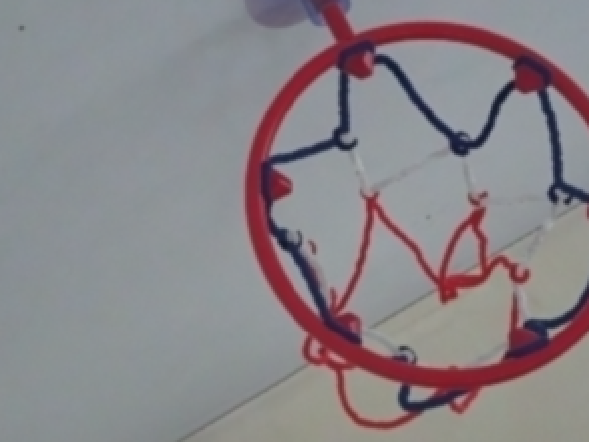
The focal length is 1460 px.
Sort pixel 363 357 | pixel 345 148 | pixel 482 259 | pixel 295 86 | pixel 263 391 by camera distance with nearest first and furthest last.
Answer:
pixel 363 357, pixel 295 86, pixel 345 148, pixel 482 259, pixel 263 391

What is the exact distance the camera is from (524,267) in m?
0.405

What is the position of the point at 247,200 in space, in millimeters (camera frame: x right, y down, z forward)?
(-11, -5, 362)

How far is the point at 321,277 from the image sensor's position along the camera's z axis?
1.268 ft

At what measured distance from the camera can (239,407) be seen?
582mm

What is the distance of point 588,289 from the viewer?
0.380 meters

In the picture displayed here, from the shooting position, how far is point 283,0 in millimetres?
396

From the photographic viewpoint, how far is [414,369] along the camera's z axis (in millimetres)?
346

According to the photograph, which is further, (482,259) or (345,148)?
(482,259)

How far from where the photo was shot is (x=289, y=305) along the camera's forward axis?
0.350 metres

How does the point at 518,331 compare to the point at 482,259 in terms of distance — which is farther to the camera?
the point at 482,259

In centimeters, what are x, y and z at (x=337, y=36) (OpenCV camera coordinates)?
(1.1, -4.8, 38.7)

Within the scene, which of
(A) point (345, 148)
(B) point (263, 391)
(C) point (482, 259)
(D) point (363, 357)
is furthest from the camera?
(B) point (263, 391)

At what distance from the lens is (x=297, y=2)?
39.9cm

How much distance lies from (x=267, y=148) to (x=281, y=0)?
0.049m

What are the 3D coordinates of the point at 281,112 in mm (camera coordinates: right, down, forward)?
(-3, -28, 374)

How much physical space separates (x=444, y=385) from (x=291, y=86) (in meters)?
0.088

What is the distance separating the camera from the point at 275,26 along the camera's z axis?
40.6cm

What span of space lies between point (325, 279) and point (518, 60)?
0.078 meters

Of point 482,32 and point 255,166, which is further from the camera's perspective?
point 482,32

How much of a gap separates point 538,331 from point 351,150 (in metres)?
0.076

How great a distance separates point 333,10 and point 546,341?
0.345 feet

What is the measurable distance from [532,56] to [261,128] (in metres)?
0.077
